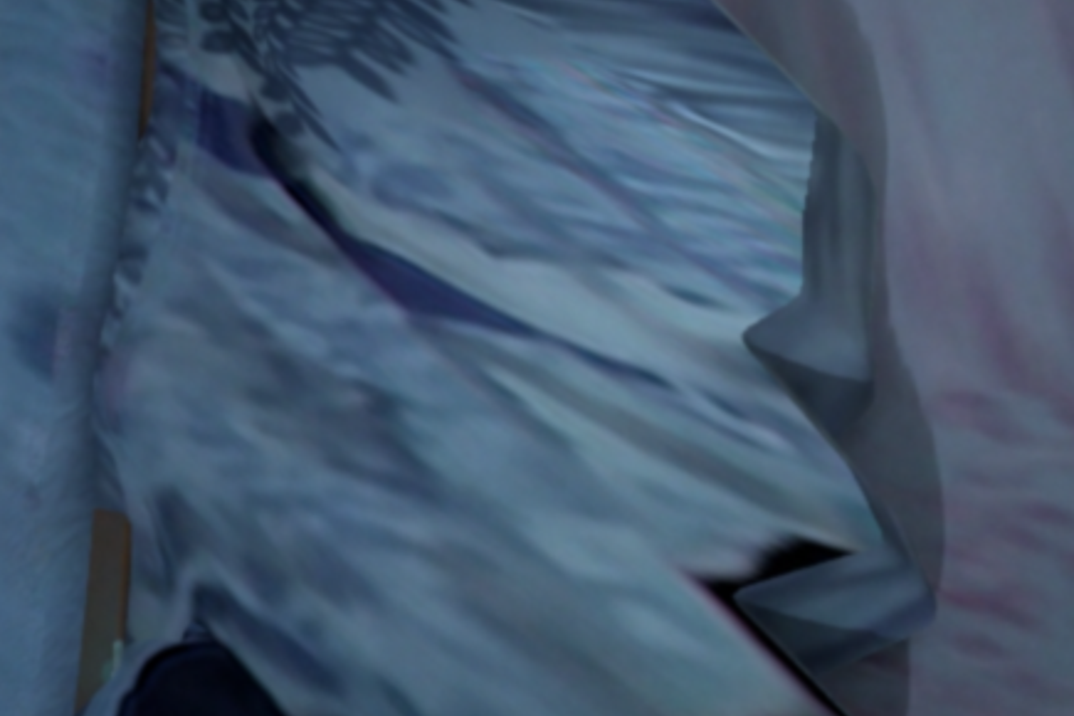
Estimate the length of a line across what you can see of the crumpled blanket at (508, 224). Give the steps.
Actual size ≈ 30.0 cm
Opposite edges: (124, 224), (875, 224)
Apparent size = 875 - 124 = 751 px
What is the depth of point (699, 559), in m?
0.630
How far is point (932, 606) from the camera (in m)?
0.714
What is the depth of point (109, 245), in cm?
60.9
